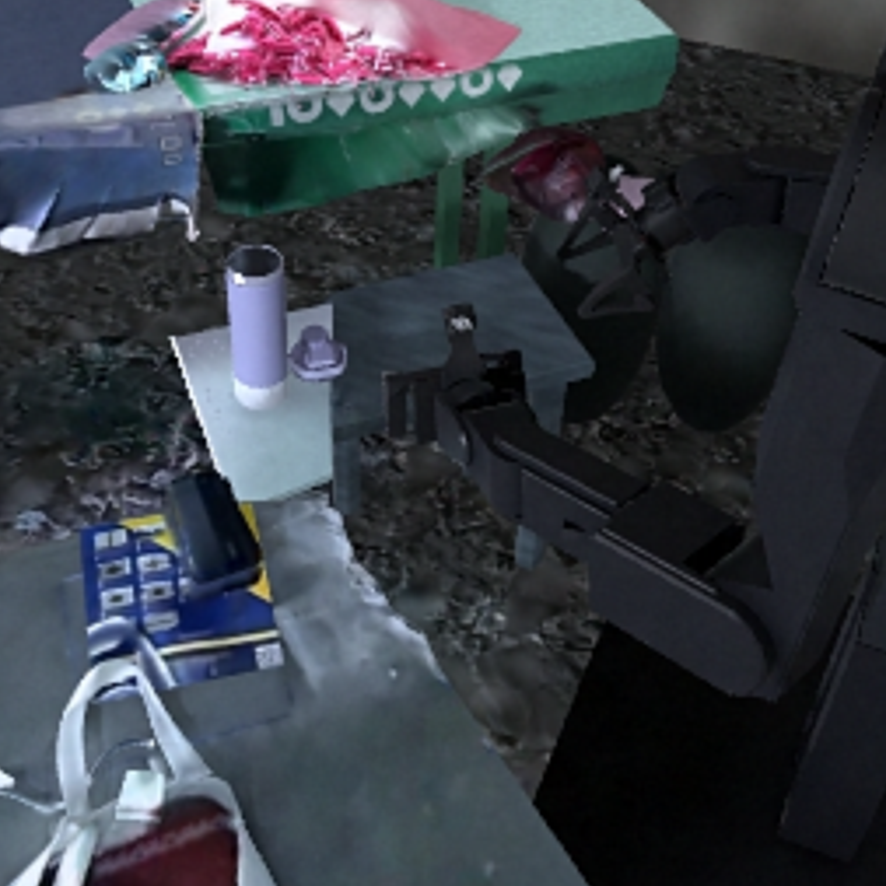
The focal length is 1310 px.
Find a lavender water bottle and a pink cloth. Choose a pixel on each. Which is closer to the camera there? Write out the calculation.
Lavender water bottle: pixel (267, 306), depth ≈ 152.7 cm
Pink cloth: pixel (173, 15), depth ≈ 169.4 cm
Compare the depths: 152.7 < 169.4
Answer: lavender water bottle
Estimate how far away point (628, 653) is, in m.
1.611
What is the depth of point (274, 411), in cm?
163.4
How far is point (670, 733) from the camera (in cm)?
152.8
